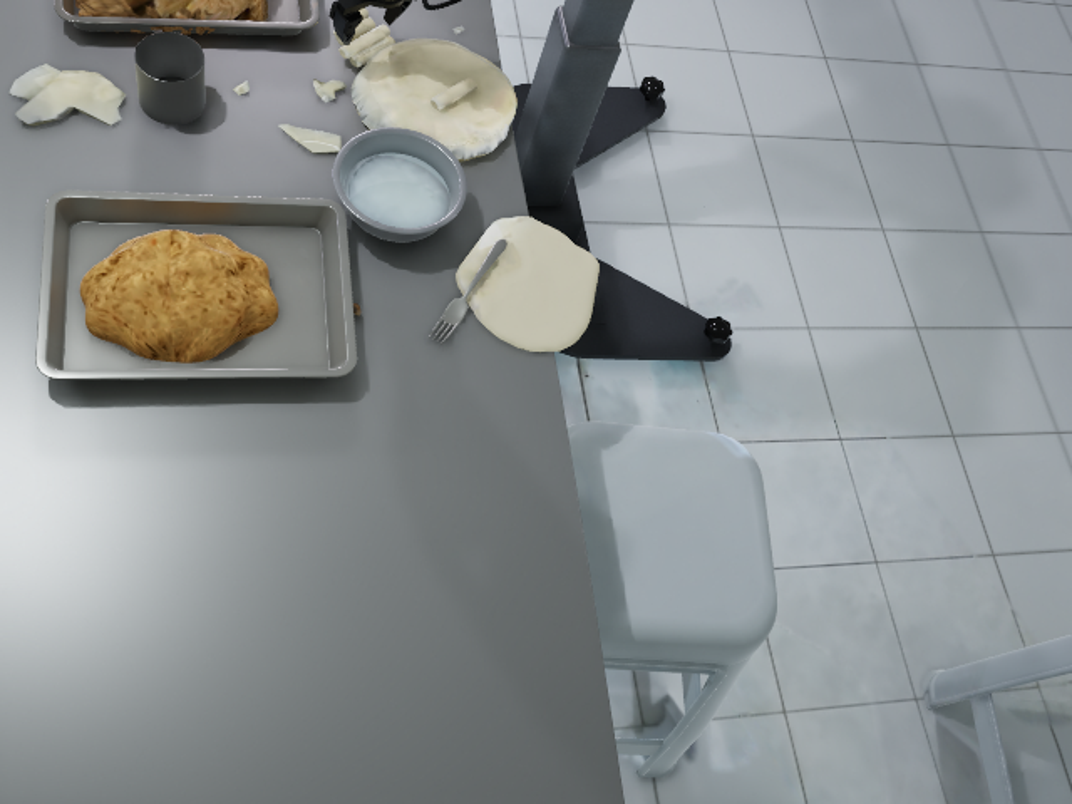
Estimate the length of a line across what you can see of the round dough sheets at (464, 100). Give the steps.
Physical span ≈ 21.6 cm
Endpoints: (377, 67), (512, 119)
Span in the image = √((512 - 377)² + (119 - 67)²) = 145 px
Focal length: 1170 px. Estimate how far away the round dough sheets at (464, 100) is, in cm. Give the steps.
Depth = focal length × physical span / span in the image = 1170 × 21.6 / 145 = 174.3 cm
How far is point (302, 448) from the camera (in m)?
1.467
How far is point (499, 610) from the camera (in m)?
1.425
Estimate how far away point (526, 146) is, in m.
2.518
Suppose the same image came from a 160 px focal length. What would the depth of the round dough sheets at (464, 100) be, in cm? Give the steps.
Depth = focal length × physical span / span in the image = 160 × 21.6 / 145 = 23.8 cm
